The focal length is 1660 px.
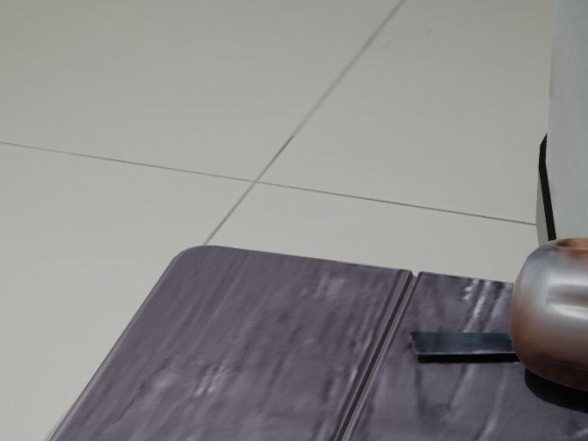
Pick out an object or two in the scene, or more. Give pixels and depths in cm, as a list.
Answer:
- flat strip (425, 338): 37.4 cm

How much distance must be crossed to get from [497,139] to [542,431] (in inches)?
37.58

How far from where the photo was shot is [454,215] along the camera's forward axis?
1188 mm

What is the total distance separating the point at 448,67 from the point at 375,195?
0.763 ft

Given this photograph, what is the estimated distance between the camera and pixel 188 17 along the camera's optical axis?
4.993 feet

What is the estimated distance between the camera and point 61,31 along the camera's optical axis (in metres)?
1.502

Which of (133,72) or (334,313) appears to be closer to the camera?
(334,313)

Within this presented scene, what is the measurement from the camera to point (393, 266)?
113.0cm

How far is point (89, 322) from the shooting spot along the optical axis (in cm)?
108.0

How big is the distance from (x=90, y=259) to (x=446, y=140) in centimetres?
30.9

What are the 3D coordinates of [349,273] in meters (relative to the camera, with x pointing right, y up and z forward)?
(0.013, -0.013, 0.404)

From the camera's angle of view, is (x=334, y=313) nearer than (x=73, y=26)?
Yes

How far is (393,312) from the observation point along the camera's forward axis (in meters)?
0.390

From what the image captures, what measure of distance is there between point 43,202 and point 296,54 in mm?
317

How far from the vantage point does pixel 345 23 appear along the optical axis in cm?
149.9

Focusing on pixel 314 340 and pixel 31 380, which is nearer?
pixel 314 340

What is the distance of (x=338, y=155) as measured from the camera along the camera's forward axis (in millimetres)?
1275

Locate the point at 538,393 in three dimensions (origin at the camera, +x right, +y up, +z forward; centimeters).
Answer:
(5.3, -3.7, 35.9)
